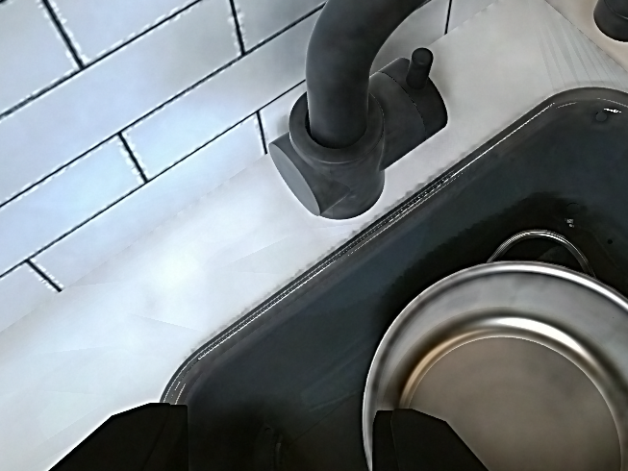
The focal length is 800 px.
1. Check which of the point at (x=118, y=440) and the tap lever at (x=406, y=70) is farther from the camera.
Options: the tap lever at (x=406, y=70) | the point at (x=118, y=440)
the tap lever at (x=406, y=70)
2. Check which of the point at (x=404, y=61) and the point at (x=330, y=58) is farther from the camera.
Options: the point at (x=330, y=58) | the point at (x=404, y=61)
the point at (x=404, y=61)
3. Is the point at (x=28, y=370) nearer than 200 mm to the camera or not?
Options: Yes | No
No
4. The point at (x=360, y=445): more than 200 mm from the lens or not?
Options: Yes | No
Yes
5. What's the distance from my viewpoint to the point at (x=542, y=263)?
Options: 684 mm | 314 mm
314 mm
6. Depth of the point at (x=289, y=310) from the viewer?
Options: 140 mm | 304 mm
304 mm
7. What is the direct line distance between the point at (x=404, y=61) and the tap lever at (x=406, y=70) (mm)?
5 mm
